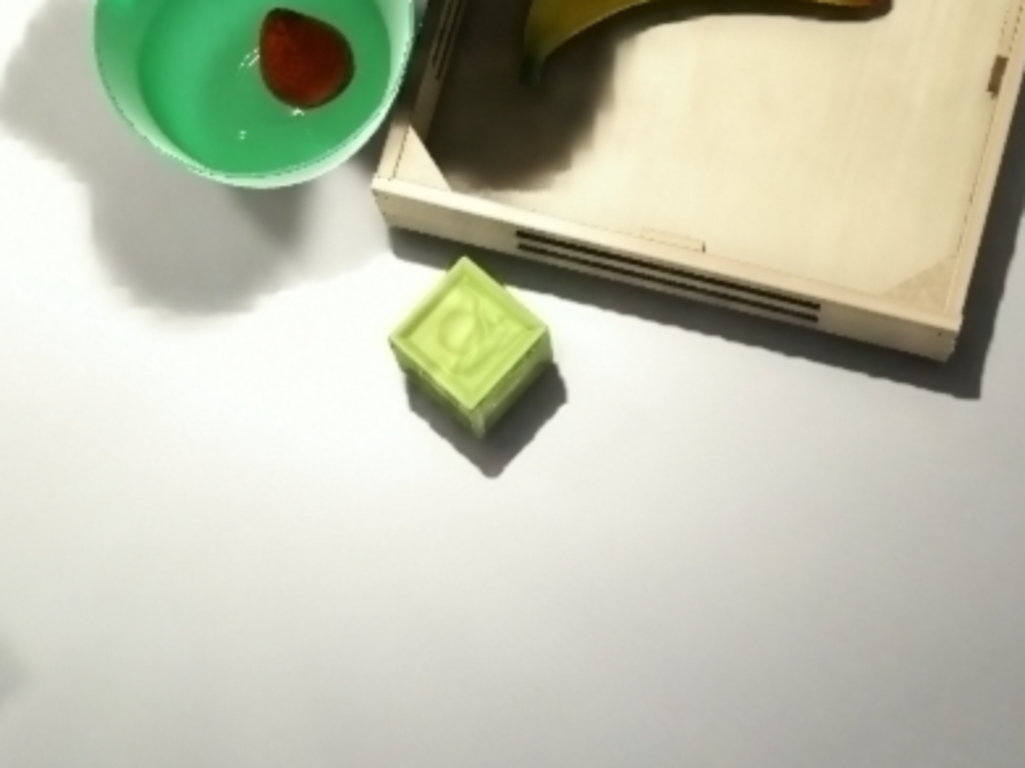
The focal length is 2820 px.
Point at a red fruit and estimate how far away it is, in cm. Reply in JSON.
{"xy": [302, 45], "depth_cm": 134.7}
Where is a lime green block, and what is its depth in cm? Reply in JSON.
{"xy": [496, 352], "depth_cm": 130.4}
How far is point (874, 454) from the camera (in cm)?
132.7
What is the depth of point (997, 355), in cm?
133.2
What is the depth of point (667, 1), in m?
1.382
